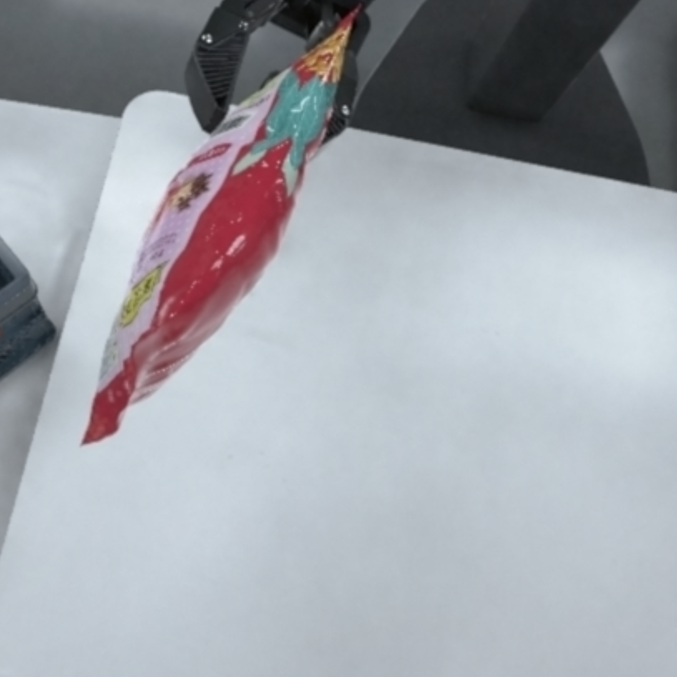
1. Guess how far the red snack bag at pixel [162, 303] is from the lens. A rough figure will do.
I'd estimate 33 centimeters.
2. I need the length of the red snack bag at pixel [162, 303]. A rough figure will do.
My estimate is 22 centimeters.
